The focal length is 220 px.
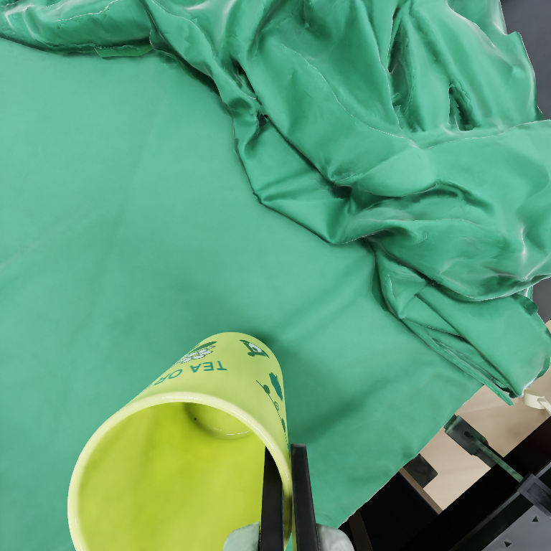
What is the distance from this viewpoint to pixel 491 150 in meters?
0.145

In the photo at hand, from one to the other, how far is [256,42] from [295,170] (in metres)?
0.107

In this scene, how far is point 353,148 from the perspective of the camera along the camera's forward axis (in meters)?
0.175

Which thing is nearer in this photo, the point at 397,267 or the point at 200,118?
the point at 397,267

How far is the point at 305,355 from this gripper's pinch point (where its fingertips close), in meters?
0.115

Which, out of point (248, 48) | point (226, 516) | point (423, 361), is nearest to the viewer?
point (226, 516)

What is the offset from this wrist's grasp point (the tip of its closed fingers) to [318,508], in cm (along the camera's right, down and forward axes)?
(3.6, 13.6, 10.4)

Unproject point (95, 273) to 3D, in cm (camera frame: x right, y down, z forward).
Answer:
(-18.1, -0.2, 21.7)

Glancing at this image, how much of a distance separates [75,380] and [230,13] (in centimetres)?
34.6

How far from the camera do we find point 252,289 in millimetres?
216

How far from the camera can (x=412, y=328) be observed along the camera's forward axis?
20.4cm

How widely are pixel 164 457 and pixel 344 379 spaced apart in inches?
6.25

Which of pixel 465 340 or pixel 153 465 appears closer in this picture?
pixel 153 465

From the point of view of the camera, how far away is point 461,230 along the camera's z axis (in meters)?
0.141

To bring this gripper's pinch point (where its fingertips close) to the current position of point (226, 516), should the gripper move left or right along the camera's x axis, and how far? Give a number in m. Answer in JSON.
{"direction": "left", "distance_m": 0.030}

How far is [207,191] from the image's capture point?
8.61 inches

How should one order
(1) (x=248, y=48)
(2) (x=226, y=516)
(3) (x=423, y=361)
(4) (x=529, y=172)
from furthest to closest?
1. (3) (x=423, y=361)
2. (1) (x=248, y=48)
3. (4) (x=529, y=172)
4. (2) (x=226, y=516)

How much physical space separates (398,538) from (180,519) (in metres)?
0.650

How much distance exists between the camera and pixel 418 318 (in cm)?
19.1

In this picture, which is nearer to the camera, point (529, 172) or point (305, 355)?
point (529, 172)

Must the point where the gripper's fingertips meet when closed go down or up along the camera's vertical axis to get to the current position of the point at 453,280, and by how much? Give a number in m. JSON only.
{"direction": "up", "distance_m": 0.080}

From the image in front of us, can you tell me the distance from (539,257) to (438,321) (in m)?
0.080

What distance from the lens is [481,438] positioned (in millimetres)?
230

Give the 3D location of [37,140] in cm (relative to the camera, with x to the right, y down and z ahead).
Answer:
(-24.6, -13.9, 22.3)

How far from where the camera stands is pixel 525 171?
13.8 cm

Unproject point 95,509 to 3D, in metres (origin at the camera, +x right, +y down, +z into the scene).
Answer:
(-0.074, 0.096, 0.088)

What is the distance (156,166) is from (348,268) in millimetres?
214
